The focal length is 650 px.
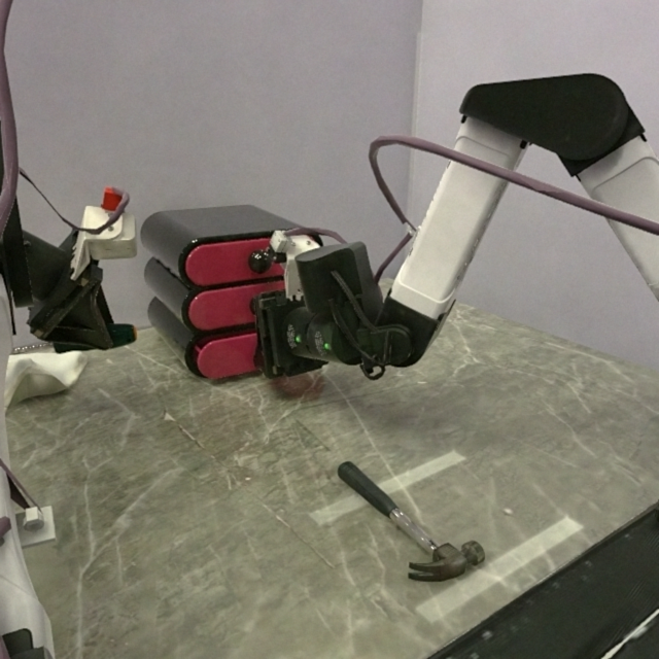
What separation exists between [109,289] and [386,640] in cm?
70.6

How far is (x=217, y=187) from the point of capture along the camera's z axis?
1038 millimetres

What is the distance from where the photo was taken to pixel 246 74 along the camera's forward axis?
1013mm

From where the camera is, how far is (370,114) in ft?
3.832

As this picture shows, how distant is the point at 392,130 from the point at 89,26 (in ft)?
1.817

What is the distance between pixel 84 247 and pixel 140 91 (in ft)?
1.321

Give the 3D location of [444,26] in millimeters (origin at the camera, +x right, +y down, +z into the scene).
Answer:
(200, -527, 1136)

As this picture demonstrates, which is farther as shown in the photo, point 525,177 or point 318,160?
point 318,160

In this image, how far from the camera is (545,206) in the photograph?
3.461 feet

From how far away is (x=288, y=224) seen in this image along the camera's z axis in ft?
2.827

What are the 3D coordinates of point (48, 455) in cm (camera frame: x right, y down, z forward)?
(-28.8, 12.9, 67.0)

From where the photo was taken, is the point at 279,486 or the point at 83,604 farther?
the point at 279,486

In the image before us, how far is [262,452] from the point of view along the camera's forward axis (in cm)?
68.2

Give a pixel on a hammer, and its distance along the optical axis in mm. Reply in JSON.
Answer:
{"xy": [438, 571], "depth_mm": 503}

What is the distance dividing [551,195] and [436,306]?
25.4 cm

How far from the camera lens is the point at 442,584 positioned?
506mm

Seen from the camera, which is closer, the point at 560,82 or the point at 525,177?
the point at 525,177

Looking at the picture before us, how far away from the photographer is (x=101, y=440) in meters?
0.701
